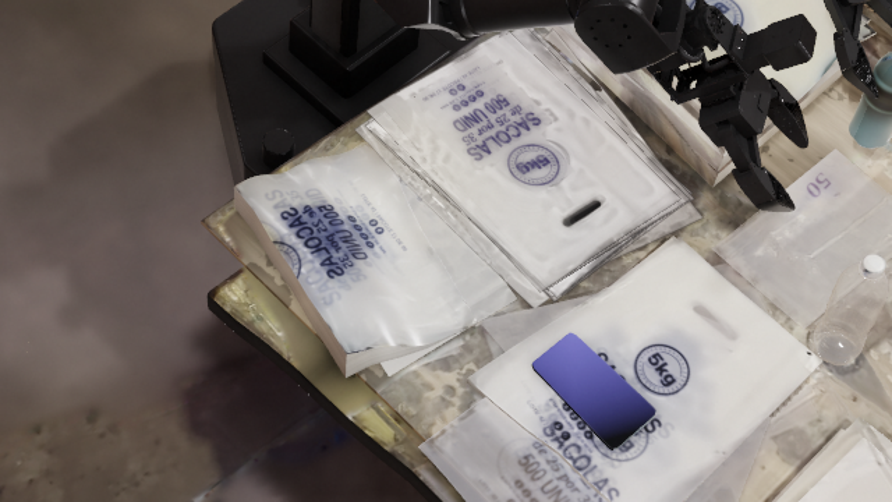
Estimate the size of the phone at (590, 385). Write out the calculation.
Physical size: about 15.1 cm
Opposite edges: (552, 345), (636, 433)
Apparent size = sqrt((636 - 552)^2 + (433 - 345)^2) = 122 px
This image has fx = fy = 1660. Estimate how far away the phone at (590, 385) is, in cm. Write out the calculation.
Distance from the camera = focal length * physical size / apparent size = 1660 * 15.1 / 122 = 205.5 cm
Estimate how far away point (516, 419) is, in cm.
200.7
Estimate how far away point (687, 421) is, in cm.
203.6
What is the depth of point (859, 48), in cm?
211.7
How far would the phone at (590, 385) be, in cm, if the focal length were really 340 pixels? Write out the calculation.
Distance from the camera = focal length * physical size / apparent size = 340 * 15.1 / 122 = 42.1 cm
